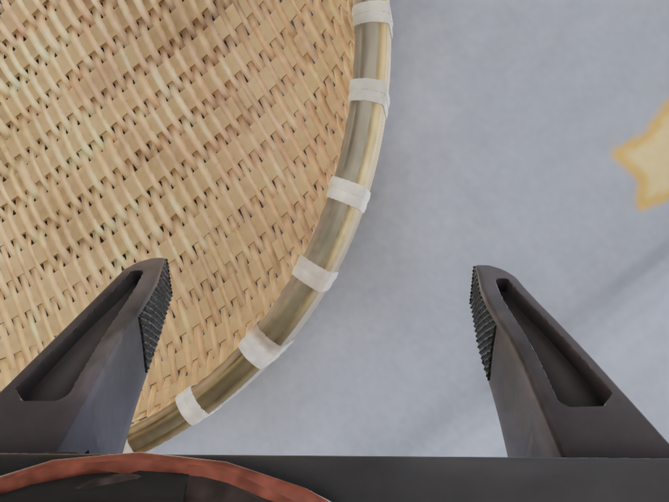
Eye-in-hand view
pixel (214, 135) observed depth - 28.7 cm
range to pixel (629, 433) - 10.5 cm
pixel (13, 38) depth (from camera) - 31.5 cm
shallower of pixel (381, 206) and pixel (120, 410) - Pixel (120, 410)
